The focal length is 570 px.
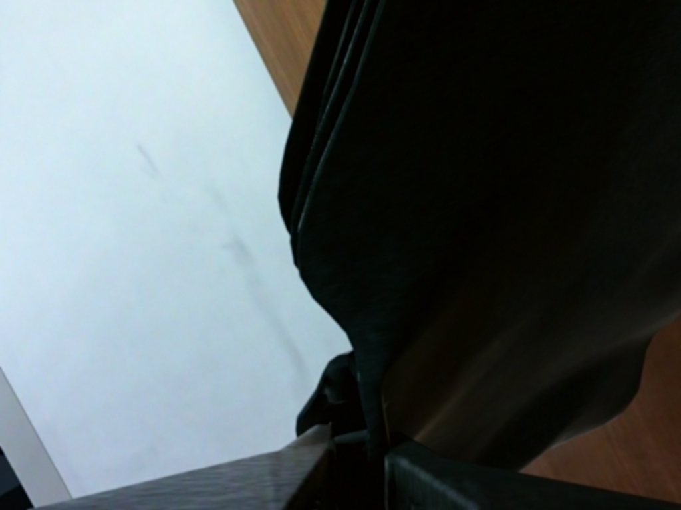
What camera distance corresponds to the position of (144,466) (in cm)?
52.2

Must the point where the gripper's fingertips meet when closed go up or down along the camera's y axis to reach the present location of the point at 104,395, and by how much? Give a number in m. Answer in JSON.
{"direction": "down", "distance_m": 0.087}

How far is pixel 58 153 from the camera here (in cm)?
53.2

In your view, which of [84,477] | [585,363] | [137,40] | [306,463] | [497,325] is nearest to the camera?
[306,463]

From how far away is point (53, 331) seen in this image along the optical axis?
19.95 inches

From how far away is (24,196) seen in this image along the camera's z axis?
0.514 metres

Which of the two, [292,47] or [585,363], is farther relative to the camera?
[292,47]

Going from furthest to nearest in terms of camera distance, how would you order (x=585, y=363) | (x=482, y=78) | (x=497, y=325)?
(x=585, y=363)
(x=497, y=325)
(x=482, y=78)

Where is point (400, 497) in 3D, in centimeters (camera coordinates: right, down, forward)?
(0.8, 3.4, 8.0)

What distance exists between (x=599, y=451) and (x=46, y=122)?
0.573m

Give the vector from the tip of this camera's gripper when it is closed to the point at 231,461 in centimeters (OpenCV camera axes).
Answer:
(-1.6, -1.5, -4.5)

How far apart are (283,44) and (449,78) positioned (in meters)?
0.549

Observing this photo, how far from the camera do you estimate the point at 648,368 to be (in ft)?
1.333

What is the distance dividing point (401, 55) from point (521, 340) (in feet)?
0.314

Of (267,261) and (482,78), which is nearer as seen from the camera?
(482,78)

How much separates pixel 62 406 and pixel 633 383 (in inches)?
18.10

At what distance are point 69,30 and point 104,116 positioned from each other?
8.9 centimetres

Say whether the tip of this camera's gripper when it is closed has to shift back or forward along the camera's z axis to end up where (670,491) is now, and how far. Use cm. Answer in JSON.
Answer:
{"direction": "forward", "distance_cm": 32.8}

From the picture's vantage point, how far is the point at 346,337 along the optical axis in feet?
2.085

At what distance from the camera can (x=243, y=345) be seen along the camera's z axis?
0.582 metres

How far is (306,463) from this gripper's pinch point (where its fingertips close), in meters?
0.048

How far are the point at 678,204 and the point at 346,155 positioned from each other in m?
0.111

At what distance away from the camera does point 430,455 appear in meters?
0.085

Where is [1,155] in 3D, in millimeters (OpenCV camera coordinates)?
(-302, -89, 510)

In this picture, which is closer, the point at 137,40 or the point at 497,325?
the point at 497,325

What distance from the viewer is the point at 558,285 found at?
0.476 feet

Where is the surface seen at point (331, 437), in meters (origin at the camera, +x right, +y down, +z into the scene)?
(-0.002, 0.032, 0.099)
